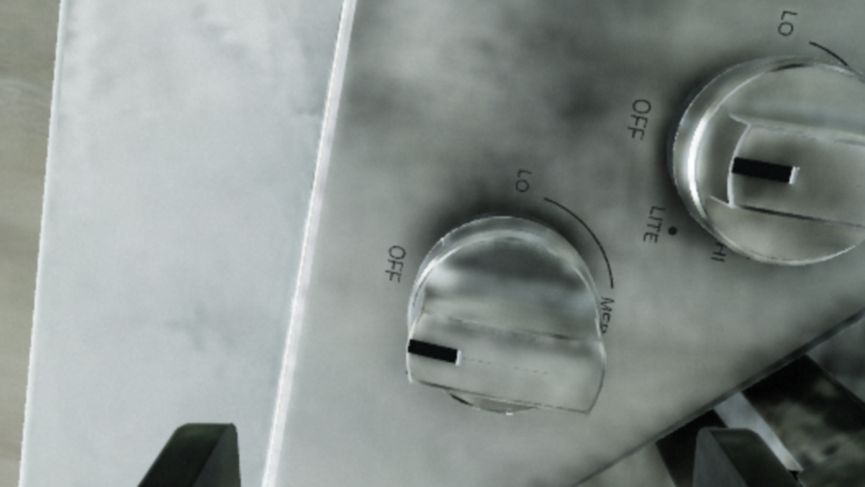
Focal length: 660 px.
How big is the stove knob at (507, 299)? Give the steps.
Real size ≈ 4.3 cm
Endpoints: (505, 413), (509, 216)
Size in pixels = sqrt((509 - 505)^2 + (413 - 216)^2) = 197 px
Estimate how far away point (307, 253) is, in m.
0.167
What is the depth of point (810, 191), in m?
0.115
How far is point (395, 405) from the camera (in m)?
0.171
